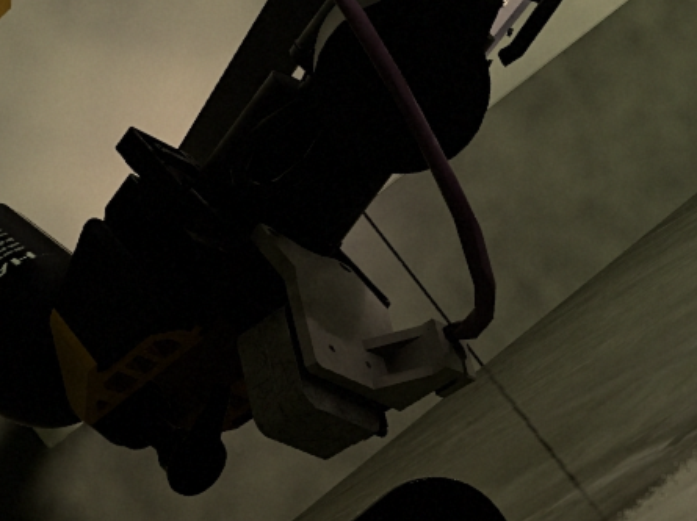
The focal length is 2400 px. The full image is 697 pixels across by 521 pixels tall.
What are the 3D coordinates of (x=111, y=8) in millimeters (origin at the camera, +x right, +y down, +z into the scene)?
(-256, -273, 2583)

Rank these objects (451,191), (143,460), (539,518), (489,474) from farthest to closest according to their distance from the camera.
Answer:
1. (143,460)
2. (489,474)
3. (539,518)
4. (451,191)

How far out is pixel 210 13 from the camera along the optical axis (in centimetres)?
260.0

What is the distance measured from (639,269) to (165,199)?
1.600 m

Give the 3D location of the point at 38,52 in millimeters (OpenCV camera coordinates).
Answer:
(-333, -224, 2565)

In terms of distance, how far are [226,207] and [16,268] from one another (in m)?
0.103

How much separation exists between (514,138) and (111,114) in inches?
17.57

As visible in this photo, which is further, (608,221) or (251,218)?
(608,221)

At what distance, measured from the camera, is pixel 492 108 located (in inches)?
104.50

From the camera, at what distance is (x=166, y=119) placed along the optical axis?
258.0 cm

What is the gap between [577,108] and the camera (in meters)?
2.670

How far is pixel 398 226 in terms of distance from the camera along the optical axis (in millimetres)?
2623

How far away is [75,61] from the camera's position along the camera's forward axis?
2570 millimetres

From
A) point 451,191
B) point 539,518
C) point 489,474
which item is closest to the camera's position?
point 451,191

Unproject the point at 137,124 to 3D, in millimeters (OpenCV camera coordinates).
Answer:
(-228, -147, 2574)

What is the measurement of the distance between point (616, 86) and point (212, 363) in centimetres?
184.1

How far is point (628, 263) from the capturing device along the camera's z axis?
8.252 ft

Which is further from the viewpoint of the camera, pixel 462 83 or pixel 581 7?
pixel 581 7

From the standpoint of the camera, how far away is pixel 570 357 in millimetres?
2151

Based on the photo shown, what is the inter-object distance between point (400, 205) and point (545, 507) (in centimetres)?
110.1

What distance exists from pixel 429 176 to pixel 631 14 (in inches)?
11.73

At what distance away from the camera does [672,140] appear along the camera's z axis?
2.684m

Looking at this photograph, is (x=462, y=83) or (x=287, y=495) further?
(x=287, y=495)
